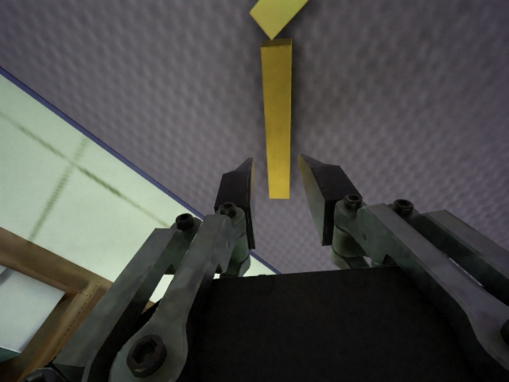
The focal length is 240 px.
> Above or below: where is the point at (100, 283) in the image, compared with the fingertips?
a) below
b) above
a
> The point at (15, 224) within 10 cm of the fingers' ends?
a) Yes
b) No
b
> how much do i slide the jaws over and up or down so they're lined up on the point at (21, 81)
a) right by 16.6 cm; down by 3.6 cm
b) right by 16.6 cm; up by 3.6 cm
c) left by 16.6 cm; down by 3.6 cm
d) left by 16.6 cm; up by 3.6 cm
d
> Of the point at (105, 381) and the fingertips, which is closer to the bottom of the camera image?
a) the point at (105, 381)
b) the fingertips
a
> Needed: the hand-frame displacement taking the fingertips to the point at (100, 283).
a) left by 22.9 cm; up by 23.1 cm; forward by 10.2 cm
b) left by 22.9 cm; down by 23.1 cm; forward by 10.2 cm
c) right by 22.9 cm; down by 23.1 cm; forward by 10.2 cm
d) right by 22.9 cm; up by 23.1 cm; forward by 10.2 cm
b
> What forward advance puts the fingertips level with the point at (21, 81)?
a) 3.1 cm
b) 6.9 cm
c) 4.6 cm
c
